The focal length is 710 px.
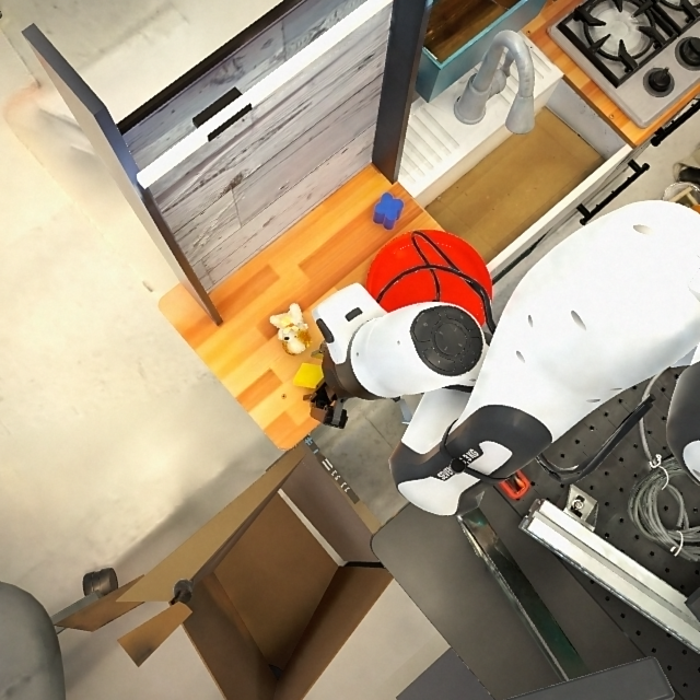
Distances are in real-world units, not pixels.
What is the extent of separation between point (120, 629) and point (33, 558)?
238mm

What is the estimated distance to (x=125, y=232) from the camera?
164.8cm

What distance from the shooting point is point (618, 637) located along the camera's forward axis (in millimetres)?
835

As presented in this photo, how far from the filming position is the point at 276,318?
3.283 ft

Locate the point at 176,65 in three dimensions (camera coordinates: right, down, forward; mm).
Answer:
(-421, -692, 1735)

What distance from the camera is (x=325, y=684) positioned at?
4.827ft

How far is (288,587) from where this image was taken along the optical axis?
1.50 meters

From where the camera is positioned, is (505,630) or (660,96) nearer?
(505,630)

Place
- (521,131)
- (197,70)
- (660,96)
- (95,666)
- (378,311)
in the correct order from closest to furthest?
1. (197,70)
2. (378,311)
3. (521,131)
4. (660,96)
5. (95,666)

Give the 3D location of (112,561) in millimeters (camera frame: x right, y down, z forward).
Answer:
(-501, 446, 1505)

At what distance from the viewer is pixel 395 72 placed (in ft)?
2.75

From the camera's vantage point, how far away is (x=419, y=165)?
1.09 m

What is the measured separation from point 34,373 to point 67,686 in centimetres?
65.5

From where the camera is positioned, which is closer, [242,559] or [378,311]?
[378,311]

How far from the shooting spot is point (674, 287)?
0.40 meters

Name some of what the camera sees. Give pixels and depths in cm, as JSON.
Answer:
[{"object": "grey faucet", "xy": [525, 108], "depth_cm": 92.9}, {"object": "blue block", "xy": [388, 214], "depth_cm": 102.5}]

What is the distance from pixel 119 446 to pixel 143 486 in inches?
3.98

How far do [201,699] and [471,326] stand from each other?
115.8 cm
